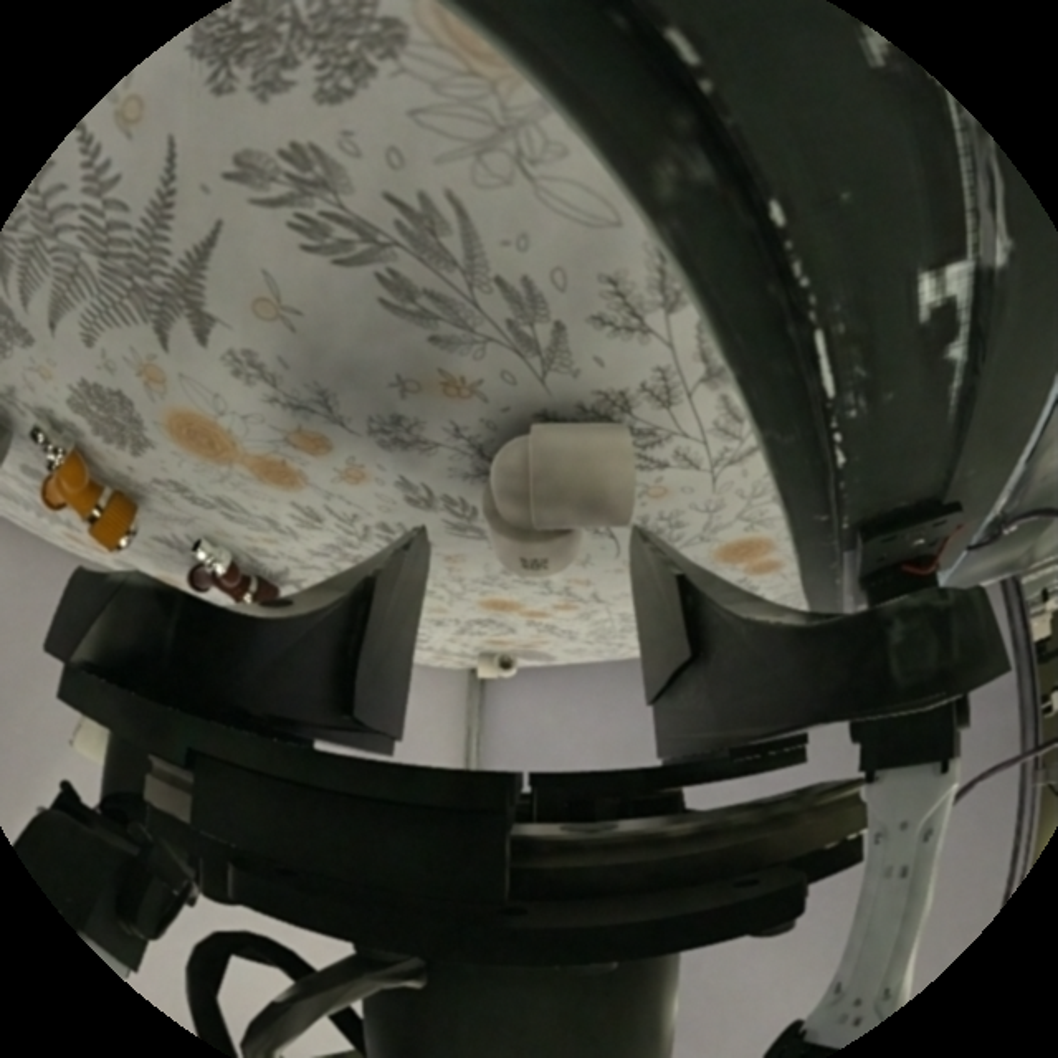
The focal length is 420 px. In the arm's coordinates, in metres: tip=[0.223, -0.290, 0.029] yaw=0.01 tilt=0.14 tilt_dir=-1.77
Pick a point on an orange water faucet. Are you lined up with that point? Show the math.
Orange water faucet: pixel (85, 495)
Spot straight below the gripper: (529, 519)
Error right in the picture: about -0.269 m
Error up in the picture: about 0.002 m
Picture right, in the arm's axes = (cos(yaw), sin(yaw)) = (cos(0.01), sin(0.01)) = (1.000, 0.010)
Picture up, in the arm's axes = (-sin(yaw), cos(yaw)) = (-0.010, 1.000)
Move = error right * picture right + error up * picture up = -0.269 * (1.000, 0.010) + 0.002 * (-0.010, 1.000) = (-0.269, -0.001) m
Goal = tip + move = (0.223, -0.290) + (-0.269, -0.001) = (-0.046, -0.291) m
Distance to move = sqrt((-0.269)^2 + (-0.001)^2) = 0.269 m
Lined up (within 0.02 m)? 0.269 >= 0.02, so no
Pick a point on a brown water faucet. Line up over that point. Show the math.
Brown water faucet: pixel (232, 584)
Spot straight below the gripper: (529, 519)
Error right in the picture: about -0.238 m
Error up in the picture: about -0.140 m
Picture right, in the arm's axes = (cos(yaw), sin(yaw)) = (cos(0.01), sin(0.01)) = (1.000, 0.010)
Picture up, in the arm's axes = (-sin(yaw), cos(yaw)) = (-0.010, 1.000)
Move = error right * picture right + error up * picture up = -0.238 * (1.000, 0.010) + (-0.140) * (-0.010, 1.000) = (-0.237, -0.142) m
Goal = tip + move = (0.223, -0.290) + (-0.237, -0.142) = (-0.014, -0.432) m
Distance to move = sqrt((-0.237)^2 + (-0.142)^2) = 0.276 m
Lined up to begin with (within 0.02 m)? 0.276 >= 0.02, so no
